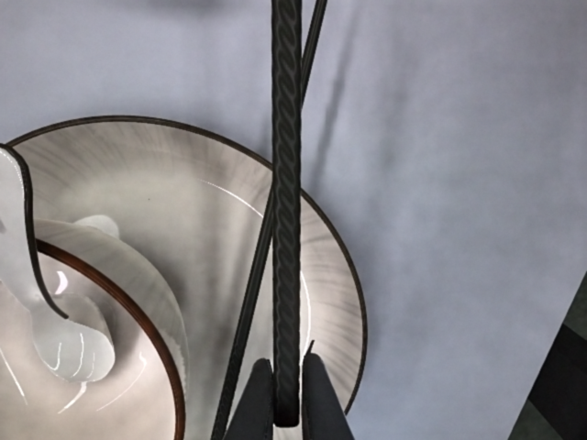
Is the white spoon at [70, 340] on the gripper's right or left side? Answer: I'd say left.
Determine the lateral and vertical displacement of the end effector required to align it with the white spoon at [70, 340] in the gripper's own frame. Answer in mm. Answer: Go 97 mm left and 46 mm down.
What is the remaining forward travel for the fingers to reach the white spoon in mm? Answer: 50 mm along the approach axis.
